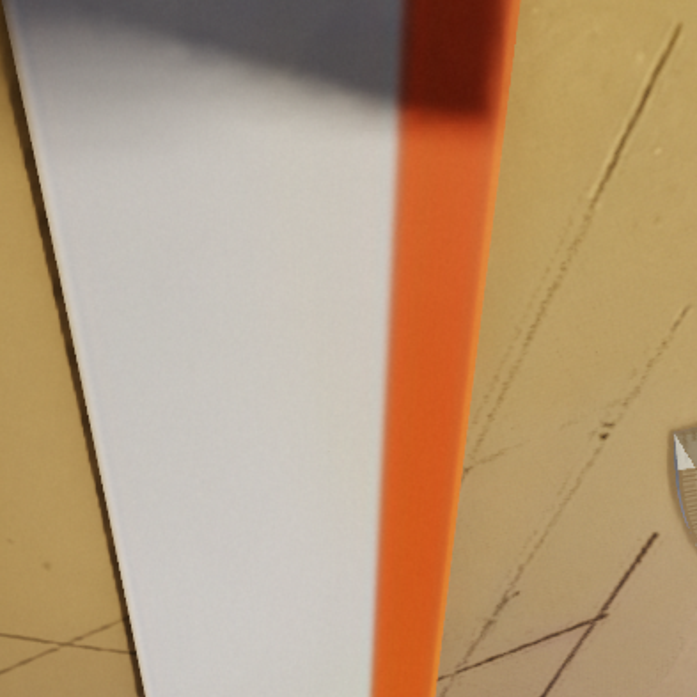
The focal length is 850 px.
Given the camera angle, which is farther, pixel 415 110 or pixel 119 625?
pixel 119 625

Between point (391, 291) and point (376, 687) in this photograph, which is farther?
point (376, 687)

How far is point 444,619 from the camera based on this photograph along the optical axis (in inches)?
6.37

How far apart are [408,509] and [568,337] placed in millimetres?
40

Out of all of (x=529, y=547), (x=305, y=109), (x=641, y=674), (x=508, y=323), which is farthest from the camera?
(x=641, y=674)

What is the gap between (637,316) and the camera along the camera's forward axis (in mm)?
127

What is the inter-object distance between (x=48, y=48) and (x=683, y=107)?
78 millimetres

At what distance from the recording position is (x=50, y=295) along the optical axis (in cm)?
12.1

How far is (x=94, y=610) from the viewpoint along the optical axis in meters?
0.162

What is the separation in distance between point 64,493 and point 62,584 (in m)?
0.024

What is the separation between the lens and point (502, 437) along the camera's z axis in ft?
0.459

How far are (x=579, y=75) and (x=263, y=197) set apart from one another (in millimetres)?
42

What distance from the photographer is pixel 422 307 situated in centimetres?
12.0

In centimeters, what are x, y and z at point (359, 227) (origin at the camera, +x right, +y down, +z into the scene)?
(0.1, -1.6, 11.2)

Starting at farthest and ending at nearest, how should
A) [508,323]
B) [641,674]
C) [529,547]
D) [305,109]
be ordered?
[641,674] → [529,547] → [508,323] → [305,109]

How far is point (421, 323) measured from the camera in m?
0.122

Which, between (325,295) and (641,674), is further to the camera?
(641,674)

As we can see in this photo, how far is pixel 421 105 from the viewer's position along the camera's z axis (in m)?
0.103

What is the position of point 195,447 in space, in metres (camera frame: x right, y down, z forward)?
(-0.024, 0.016, 0.134)

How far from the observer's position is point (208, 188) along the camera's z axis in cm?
10.8

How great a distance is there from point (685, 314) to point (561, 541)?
51 millimetres

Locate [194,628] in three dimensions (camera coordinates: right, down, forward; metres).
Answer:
(-0.029, 0.052, 0.161)
